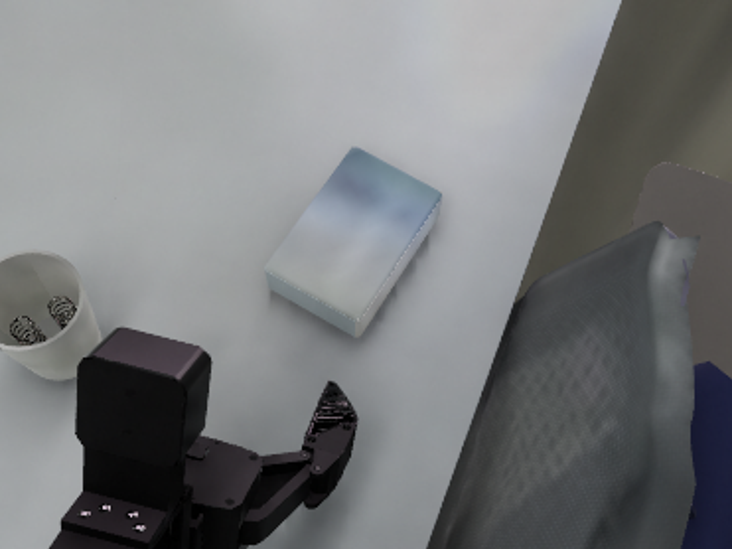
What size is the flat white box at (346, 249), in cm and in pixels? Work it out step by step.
True span ~ 12.6 cm
Edges: (307, 309), (398, 170)
Span in the image = sqrt((398 - 307)**2 + (309 - 170)**2) = 166 px
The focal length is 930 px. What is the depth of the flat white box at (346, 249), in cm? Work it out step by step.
Depth = focal length * true span / span in the image = 930 * 12.6 / 166 = 70.6 cm
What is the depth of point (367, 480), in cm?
63.5
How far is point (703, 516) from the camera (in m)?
0.514
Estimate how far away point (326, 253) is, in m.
0.664
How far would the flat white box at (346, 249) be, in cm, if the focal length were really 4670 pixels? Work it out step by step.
Depth = focal length * true span / span in the image = 4670 * 12.6 / 166 = 354.5 cm
